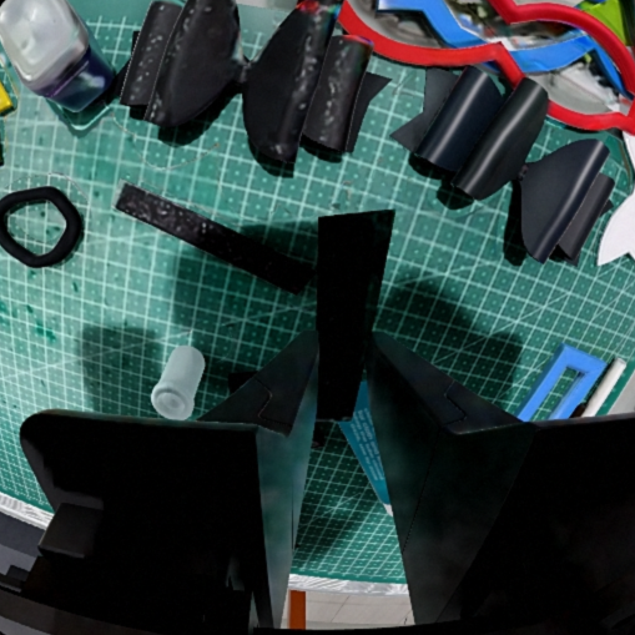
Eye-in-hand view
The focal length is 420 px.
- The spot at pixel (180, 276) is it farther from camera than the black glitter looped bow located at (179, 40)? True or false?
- true
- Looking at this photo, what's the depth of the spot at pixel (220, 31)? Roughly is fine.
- approx. 11 cm
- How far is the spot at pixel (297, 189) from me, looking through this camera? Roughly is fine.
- approx. 14 cm
